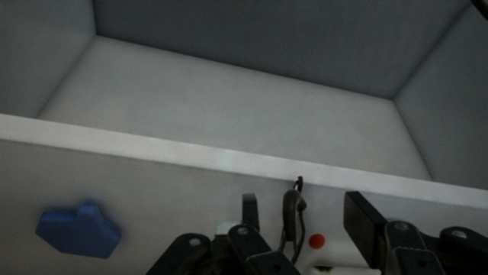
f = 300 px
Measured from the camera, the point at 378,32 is 41.3 centimeters away.
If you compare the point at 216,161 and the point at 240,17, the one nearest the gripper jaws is the point at 216,161.
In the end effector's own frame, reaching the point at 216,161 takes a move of 4.6 centimeters left, 2.0 centimeters up and 1.6 centimeters forward.
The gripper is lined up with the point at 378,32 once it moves 15.7 centimeters right and 11.9 centimeters up.
